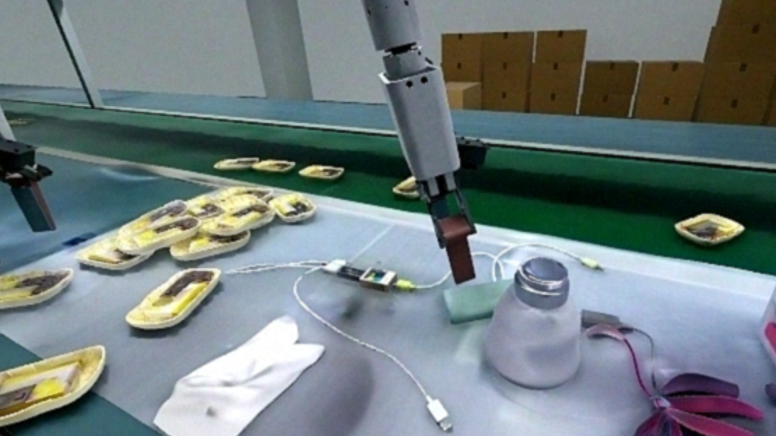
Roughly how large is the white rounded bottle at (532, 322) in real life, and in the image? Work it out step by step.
Physical span ≈ 11.2 cm
Endpoints: (532, 257), (532, 389)
Span in pixels = 389 - 257 = 132 px
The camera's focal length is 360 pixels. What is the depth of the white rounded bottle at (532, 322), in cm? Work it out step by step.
Distance from the camera = focal length · physical span / span in pixels = 360 · 11.2 / 132 = 30.5 cm
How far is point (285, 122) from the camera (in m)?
1.356
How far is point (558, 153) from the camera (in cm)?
96.2
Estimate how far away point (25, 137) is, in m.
1.276
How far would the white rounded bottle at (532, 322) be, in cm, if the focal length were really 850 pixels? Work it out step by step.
Distance from the camera = focal length · physical span / span in pixels = 850 · 11.2 / 132 = 72.1 cm
